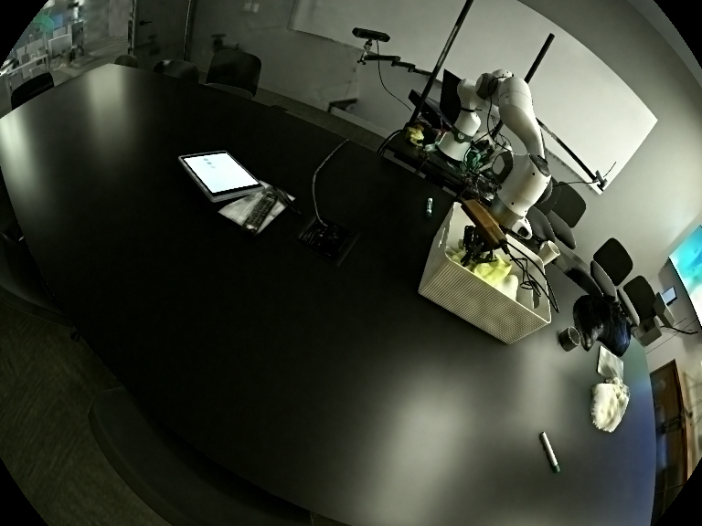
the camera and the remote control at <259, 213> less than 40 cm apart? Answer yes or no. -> No
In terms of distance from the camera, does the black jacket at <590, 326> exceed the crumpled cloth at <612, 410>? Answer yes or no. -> Yes
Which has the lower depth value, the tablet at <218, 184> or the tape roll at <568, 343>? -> The tablet
